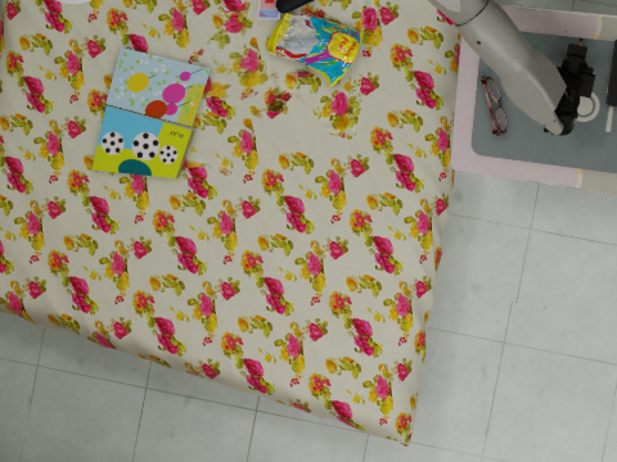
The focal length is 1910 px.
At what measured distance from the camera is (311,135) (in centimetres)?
468.2

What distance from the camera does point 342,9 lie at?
15.237ft

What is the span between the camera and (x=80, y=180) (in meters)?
4.76

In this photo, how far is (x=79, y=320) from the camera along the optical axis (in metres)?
4.76

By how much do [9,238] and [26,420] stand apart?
63.3 centimetres

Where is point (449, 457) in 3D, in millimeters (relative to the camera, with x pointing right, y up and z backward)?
(369, -595, -5016)

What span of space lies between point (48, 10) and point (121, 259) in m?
0.65

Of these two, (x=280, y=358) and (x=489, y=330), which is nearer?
(x=280, y=358)

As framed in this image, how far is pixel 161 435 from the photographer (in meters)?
5.12

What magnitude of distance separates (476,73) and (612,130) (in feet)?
1.11

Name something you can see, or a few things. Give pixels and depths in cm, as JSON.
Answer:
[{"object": "red framed glasses", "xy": [490, 84], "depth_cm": 439.1}, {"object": "picture book", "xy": [147, 146], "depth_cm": 472.2}, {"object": "colourful candy bag", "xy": [327, 45], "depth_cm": 461.5}]

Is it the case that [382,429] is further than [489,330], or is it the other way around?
[489,330]

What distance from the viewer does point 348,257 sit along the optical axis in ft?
15.30

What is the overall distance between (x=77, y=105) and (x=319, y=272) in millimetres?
735

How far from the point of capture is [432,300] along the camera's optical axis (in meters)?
4.72

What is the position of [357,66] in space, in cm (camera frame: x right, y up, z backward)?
(12.0, 40.1, -464.6)

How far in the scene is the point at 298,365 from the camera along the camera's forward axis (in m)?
4.68
